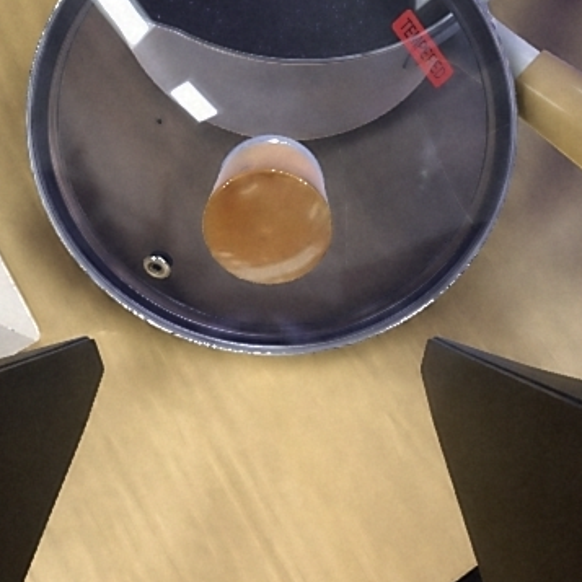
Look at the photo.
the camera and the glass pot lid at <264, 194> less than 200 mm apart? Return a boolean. True
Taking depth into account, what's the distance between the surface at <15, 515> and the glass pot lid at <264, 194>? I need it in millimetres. Looks like 85 mm.
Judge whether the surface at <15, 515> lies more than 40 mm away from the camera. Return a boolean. True
